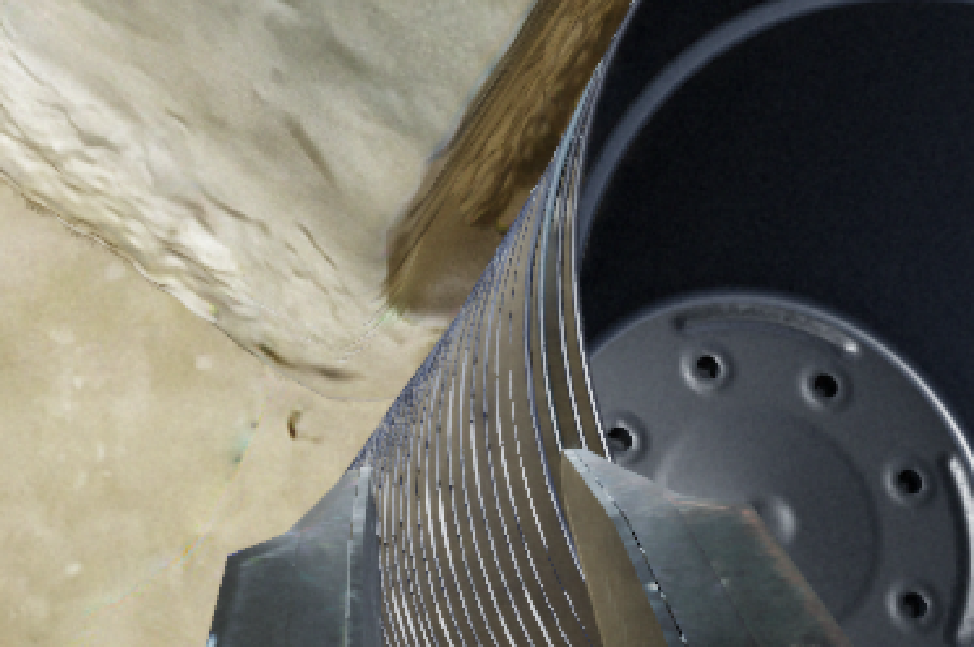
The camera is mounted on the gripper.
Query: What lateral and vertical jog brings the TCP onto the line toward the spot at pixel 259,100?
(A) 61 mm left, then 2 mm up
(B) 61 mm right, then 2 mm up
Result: (A) 61 mm left, then 2 mm up
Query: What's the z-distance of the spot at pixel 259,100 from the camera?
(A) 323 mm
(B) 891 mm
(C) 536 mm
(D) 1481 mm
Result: (C) 536 mm
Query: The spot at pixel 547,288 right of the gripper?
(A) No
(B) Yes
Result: (B) Yes
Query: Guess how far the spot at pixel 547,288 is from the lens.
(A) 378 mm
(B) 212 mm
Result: (B) 212 mm
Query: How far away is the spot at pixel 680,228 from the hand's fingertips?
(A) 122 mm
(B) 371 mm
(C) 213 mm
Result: (C) 213 mm
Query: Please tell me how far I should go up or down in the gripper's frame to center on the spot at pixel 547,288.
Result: 4 mm up.
